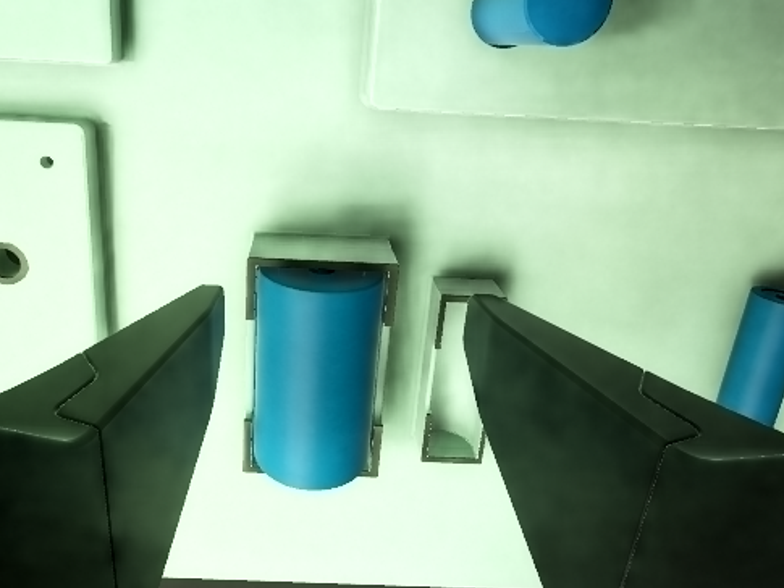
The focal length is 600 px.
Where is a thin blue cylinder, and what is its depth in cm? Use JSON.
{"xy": [765, 378], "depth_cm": 17.0}
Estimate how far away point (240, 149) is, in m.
0.165
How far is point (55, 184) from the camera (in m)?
0.158
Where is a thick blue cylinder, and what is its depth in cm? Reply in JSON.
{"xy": [306, 336], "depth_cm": 14.5}
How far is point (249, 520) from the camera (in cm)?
20.2
